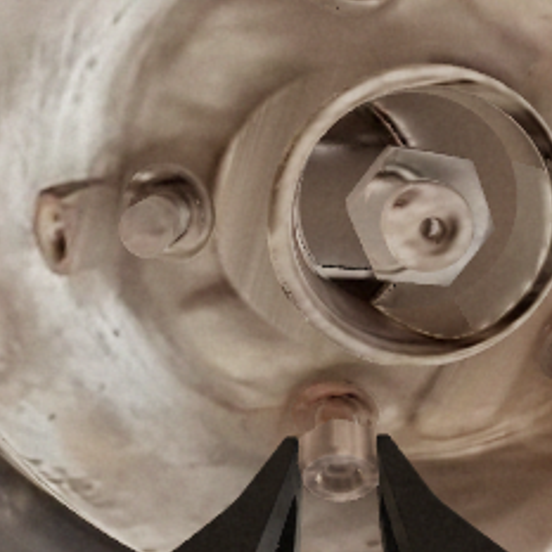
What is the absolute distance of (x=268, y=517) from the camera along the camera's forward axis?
6.5 centimetres

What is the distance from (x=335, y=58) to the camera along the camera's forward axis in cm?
8.3

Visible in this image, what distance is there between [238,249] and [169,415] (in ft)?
0.171

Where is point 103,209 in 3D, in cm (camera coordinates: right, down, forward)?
(-4.4, -1.6, 10.2)

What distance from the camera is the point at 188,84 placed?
89 millimetres

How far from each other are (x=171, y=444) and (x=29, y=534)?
4.39 inches

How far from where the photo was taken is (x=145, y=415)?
0.367 feet

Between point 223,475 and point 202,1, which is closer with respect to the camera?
point 202,1

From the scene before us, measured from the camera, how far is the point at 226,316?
110mm

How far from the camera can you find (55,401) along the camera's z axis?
99mm

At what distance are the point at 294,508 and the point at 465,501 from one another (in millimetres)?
60

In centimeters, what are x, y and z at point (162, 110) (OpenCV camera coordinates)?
(-2.7, -3.8, 9.2)

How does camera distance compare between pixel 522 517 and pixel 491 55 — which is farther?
pixel 522 517

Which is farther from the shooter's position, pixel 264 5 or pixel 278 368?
pixel 278 368

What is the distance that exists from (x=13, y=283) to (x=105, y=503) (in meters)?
0.063

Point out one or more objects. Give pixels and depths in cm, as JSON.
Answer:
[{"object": "lug nut", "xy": [347, 444], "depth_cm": 9.5}, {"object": "wheel stud", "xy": [162, 212], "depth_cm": 8.7}]

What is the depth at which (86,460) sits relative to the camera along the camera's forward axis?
0.335 ft

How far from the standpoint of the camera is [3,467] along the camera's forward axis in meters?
0.154
